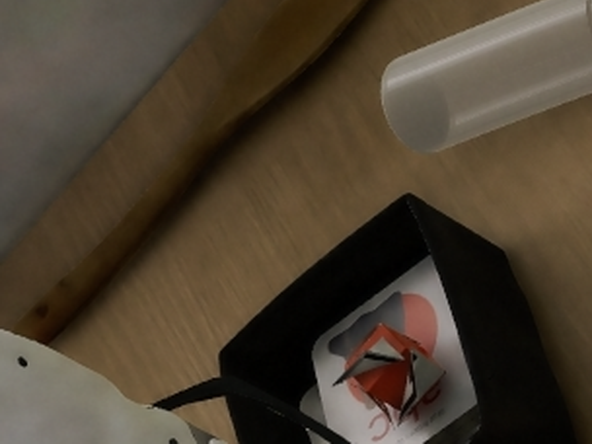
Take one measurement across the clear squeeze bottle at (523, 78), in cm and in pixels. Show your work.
Real size ≈ 4.9 cm
Opposite edges: (500, 17), (536, 112)
Size in pixels = √((536 − 500)² + (112 − 17)²) = 102 px
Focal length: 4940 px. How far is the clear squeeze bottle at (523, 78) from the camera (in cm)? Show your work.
Depth = focal length × real size / size in pixels = 4940 × 4.9 / 102 = 237.3 cm
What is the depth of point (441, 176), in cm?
245.7
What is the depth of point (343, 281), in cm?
239.3
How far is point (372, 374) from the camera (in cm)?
232.0
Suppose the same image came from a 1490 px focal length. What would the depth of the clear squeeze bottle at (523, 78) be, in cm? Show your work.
Depth = focal length × real size / size in pixels = 1490 × 4.9 / 102 = 71.6 cm
